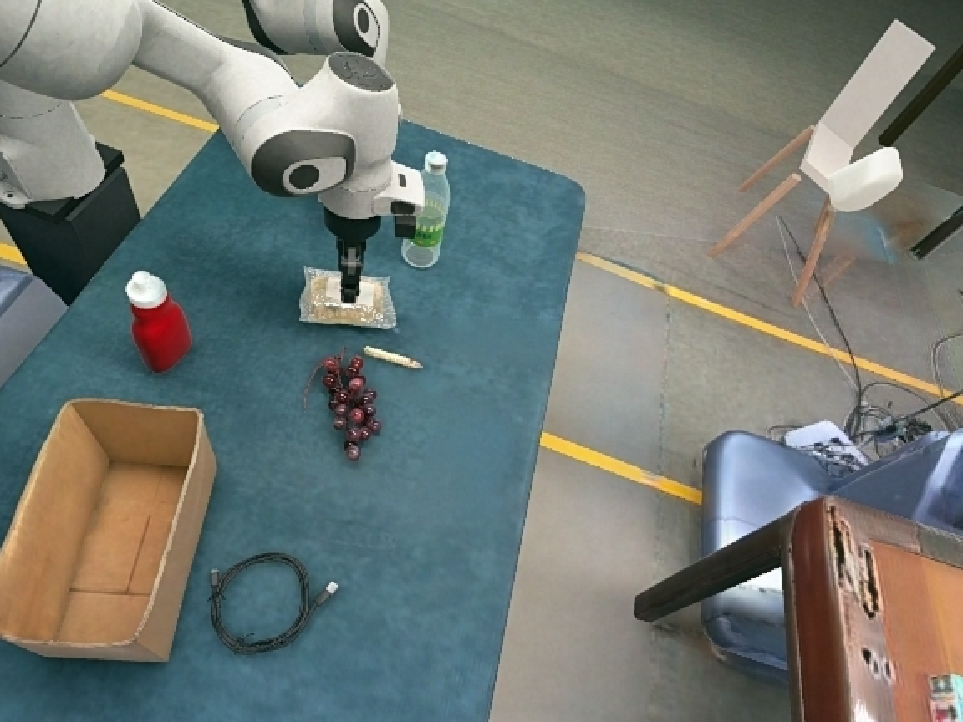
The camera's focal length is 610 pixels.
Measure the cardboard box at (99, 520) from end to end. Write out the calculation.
Real size ~ 26.0 cm
Opposite edges: (64, 658), (129, 403)
Size in the image = sqrt((129 - 64)**2 + (658 - 403)**2) = 263 px
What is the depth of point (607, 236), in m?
2.369
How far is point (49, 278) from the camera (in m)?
1.104
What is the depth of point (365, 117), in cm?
63.7
